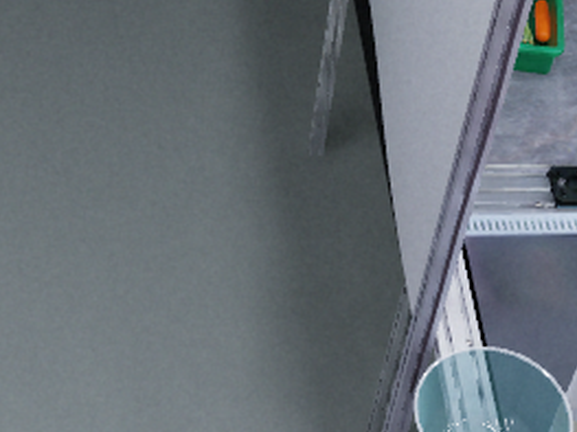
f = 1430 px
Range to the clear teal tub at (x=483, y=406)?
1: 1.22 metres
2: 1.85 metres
2
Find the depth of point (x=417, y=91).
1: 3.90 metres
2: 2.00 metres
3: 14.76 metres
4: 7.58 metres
2
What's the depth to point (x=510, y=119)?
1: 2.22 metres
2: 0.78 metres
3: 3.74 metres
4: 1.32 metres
1
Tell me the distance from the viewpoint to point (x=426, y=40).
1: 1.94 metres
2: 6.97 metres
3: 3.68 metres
1
